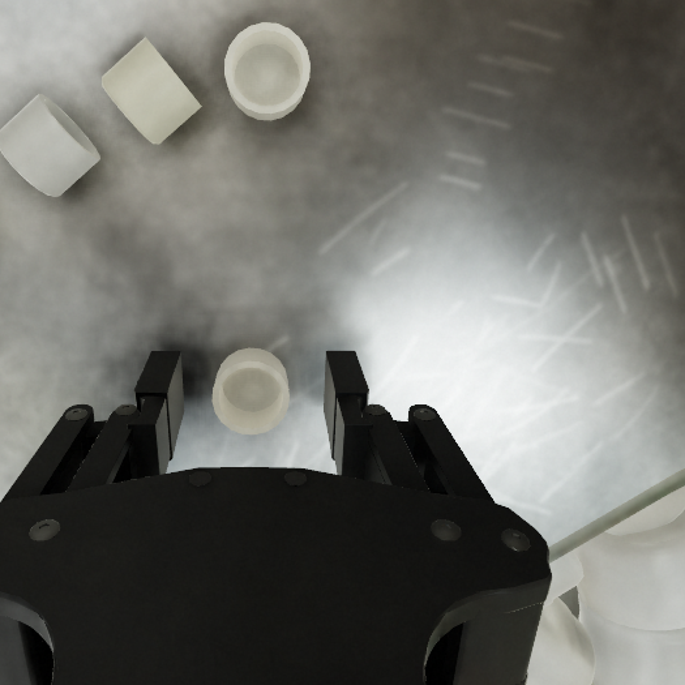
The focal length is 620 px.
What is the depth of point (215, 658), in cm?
7.4
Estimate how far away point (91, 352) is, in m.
0.16
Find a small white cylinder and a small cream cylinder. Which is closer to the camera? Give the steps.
Small white cylinder: at (264, 388), depth ~ 16.3 cm
Small cream cylinder: at (161, 103), depth ~ 13.4 cm
Compare the depths: 13.4 < 16.3
Closer to the camera: small cream cylinder
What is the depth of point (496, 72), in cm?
14.9
